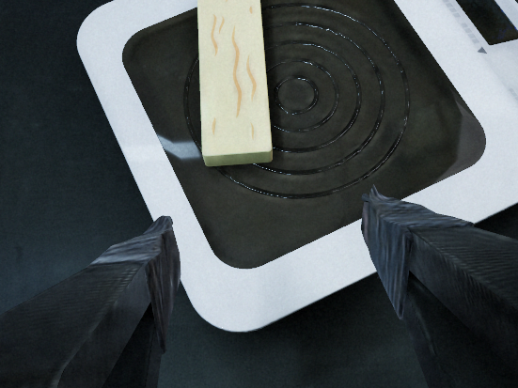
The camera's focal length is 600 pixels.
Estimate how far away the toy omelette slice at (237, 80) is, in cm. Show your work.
Actual size ~ 2.5 cm
Edges: (200, 83), (266, 79)
Size in the image = sqrt((266 - 200)**2 + (83 - 79)**2) = 66 px
Depth = focal length * actual size / size in the image = 600 * 2.5 / 66 = 22.7 cm
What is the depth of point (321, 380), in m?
0.232
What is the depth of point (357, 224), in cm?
21.7
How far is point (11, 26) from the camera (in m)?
0.292
